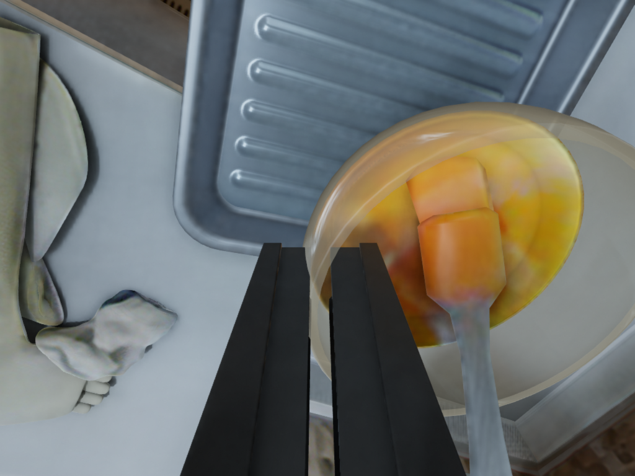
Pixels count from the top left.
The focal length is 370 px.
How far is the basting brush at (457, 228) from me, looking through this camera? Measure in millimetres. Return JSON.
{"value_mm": 103}

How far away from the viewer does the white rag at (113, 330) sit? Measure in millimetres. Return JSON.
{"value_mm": 359}

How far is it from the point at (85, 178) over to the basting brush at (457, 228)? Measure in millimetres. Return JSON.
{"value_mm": 296}

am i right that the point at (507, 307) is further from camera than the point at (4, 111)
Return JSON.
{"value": false}

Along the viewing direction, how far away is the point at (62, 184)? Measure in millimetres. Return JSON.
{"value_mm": 294}

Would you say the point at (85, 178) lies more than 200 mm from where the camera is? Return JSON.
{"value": true}

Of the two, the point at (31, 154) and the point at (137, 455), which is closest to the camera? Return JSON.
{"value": "point at (31, 154)"}

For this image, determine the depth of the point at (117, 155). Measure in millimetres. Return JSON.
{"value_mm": 303}

